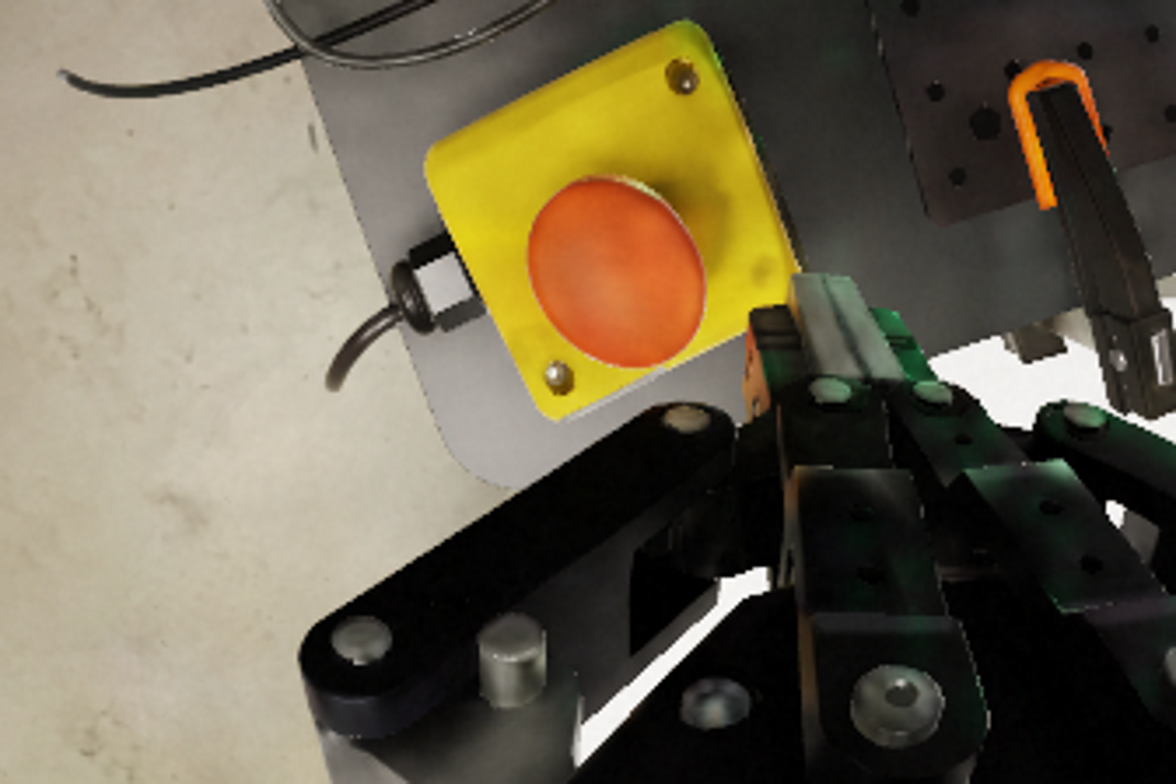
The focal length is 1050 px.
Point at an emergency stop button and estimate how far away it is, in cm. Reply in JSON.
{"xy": [600, 274], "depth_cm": 19.9}
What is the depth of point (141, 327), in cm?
114.4
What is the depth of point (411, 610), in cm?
9.1
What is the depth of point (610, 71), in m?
0.233
